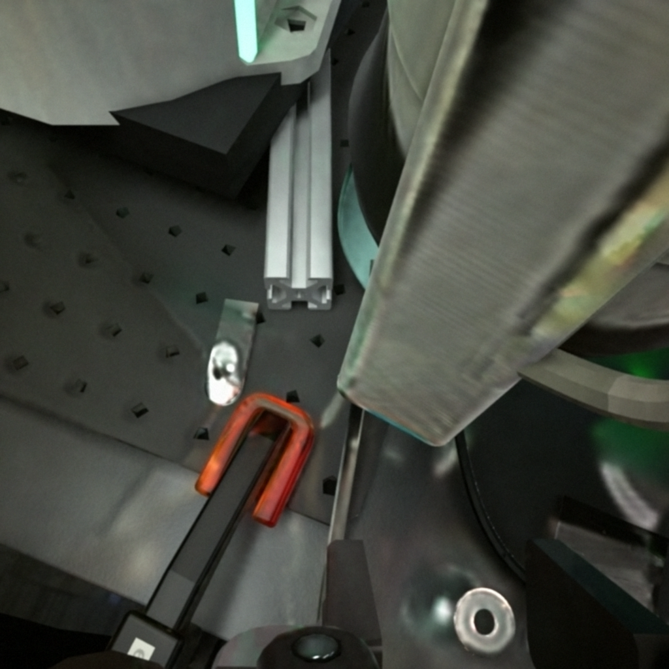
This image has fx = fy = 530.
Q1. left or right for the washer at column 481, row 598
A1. For the washer at column 481, row 598, it's right.

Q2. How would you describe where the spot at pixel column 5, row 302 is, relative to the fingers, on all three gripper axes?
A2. Looks like 15.1 cm left, 6.8 cm up and 11.1 cm forward.

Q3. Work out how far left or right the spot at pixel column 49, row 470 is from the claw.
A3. Looks like 12.5 cm left.

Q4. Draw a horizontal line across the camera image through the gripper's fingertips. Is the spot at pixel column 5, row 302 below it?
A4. No.

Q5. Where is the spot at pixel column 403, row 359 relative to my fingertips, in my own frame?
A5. Roughly 0.6 cm left, 4.3 cm up and 0.6 cm forward.

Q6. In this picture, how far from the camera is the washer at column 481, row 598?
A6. Its depth is about 18.2 cm.

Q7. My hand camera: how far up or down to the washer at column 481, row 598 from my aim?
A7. Looks like 3.8 cm down.

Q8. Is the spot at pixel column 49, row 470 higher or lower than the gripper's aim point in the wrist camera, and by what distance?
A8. The spot at pixel column 49, row 470 is 0.4 cm up.

